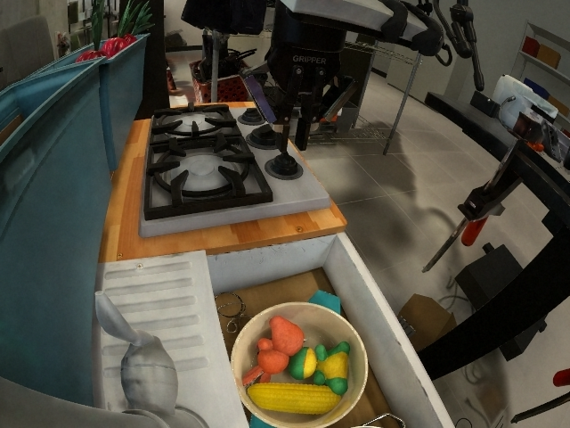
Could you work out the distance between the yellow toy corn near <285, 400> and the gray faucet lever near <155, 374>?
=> 148 mm.
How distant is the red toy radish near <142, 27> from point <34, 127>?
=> 316 mm.
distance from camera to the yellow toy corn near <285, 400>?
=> 198 mm.
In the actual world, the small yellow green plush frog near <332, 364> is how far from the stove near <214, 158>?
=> 276 mm.
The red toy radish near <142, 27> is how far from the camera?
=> 264 mm.
